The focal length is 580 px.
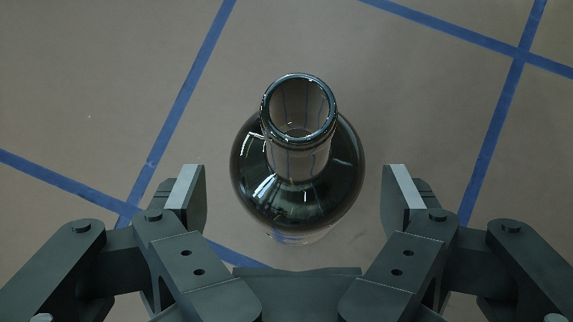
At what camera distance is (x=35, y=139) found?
464 mm

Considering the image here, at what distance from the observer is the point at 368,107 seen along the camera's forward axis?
1.527 ft

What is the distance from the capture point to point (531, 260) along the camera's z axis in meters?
0.139

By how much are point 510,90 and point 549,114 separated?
1.40 inches

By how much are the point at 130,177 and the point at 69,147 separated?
0.057 meters

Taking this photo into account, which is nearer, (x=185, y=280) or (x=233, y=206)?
(x=185, y=280)

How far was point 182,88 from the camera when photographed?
18.54 inches

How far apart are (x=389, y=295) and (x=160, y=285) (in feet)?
0.185

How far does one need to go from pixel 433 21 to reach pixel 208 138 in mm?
210

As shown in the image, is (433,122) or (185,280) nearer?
(185,280)

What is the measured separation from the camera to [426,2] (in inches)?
19.07

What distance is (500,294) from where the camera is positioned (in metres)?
0.156

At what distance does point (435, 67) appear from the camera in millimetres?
472

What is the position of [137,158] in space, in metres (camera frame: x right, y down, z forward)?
(-0.118, -0.002, 0.459)

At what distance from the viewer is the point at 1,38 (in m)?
0.483

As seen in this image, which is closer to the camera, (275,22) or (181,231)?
(181,231)

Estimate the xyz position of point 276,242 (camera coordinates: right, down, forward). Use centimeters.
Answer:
(-0.8, 6.3, 44.4)

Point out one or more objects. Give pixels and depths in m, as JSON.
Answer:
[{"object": "black wine bottle", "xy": [309, 159], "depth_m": 0.230}]
